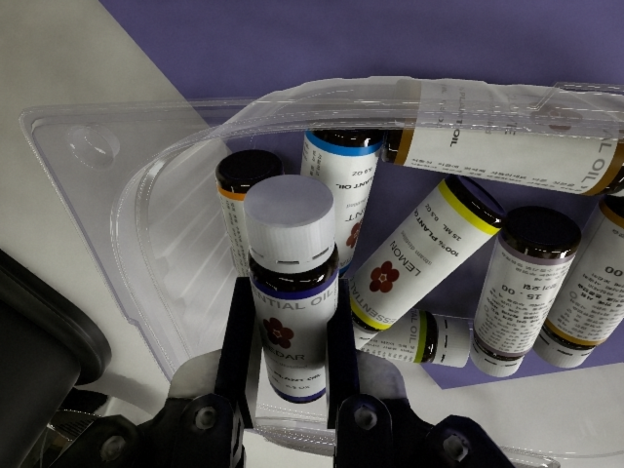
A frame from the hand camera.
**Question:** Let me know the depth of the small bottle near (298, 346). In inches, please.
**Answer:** Roughly 4.3 in.

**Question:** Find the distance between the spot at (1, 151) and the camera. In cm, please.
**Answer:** The camera is 17.4 cm from the spot at (1, 151).

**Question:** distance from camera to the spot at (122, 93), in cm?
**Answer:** Maybe 14.3 cm.

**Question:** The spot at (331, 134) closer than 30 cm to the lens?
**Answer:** Yep

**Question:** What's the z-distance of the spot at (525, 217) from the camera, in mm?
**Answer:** The camera is 133 mm from the spot at (525, 217).

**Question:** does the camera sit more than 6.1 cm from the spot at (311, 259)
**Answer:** Yep

